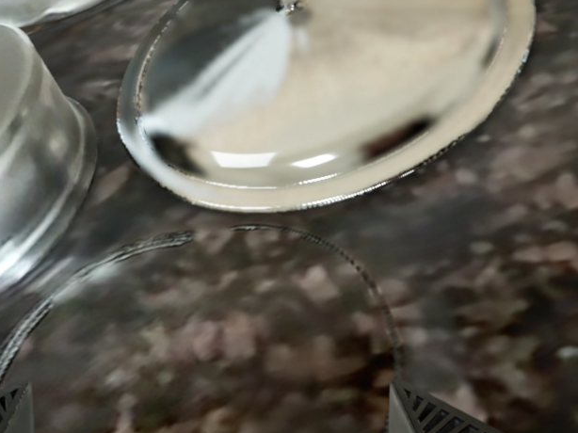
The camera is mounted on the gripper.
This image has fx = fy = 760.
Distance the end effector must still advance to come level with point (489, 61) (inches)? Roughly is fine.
7 in

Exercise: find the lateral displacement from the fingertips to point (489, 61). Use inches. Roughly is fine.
5 in to the right

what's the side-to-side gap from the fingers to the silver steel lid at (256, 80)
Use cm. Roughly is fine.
2 cm to the right

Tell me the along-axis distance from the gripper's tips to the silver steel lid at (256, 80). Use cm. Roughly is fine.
19 cm

